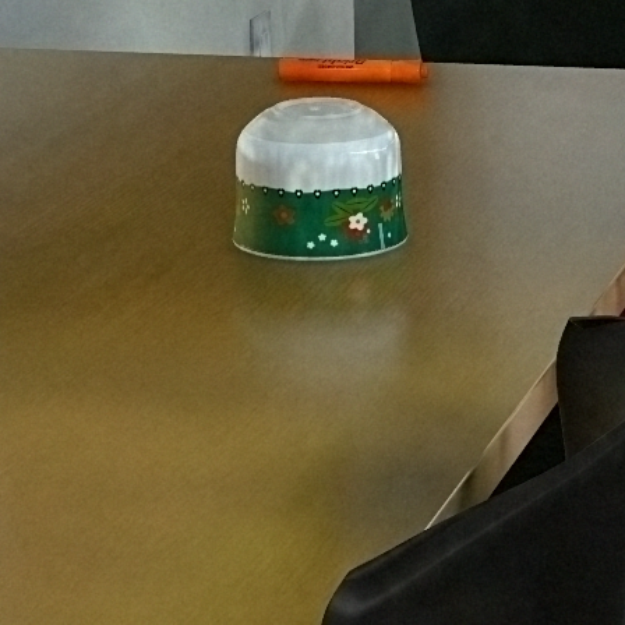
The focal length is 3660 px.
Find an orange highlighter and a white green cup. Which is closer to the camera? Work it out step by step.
Orange highlighter: at (318, 74), depth ≈ 298.1 cm
White green cup: at (343, 196), depth ≈ 241.3 cm
Comparison: 241.3 < 298.1
Answer: white green cup
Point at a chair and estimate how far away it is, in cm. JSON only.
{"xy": [508, 564], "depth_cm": 161.8}
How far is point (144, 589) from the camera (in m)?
1.80
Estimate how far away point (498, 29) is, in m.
3.67
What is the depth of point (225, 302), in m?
2.32
